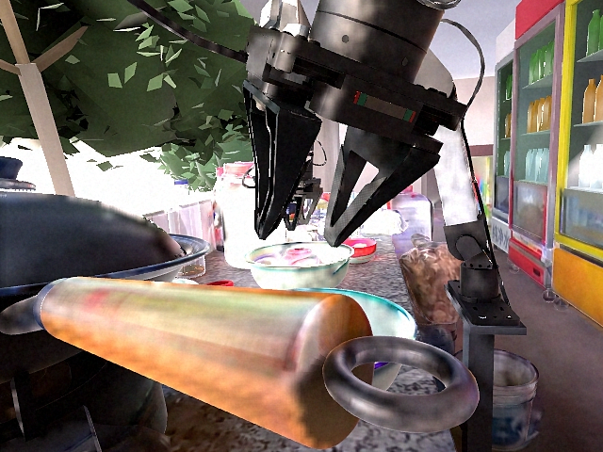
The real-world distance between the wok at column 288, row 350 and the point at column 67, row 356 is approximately 11 in.
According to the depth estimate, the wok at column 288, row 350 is 3 in from the camera.
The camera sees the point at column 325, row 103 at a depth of 7 in.
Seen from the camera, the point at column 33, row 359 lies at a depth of 10 in.
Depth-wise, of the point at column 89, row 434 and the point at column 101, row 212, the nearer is the point at column 89, row 434.
